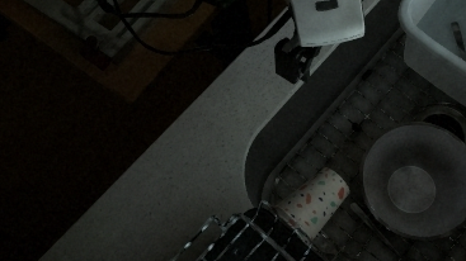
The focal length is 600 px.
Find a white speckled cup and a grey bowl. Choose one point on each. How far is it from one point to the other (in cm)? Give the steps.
White speckled cup: at (304, 202), depth ≈ 95.3 cm
Grey bowl: at (419, 200), depth ≈ 103.0 cm
Difference in the image plane ≈ 20.0 cm
Depth difference = 103.0 - 95.3 = 7.7 cm
Total distance = √(difference in the image plane² + depth difference²) = √(20.0² + 7.7²) = 21.4 cm
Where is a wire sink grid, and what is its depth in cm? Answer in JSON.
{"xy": [366, 76], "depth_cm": 112.2}
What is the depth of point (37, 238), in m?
1.69
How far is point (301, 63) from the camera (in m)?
0.70
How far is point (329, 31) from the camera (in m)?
0.56
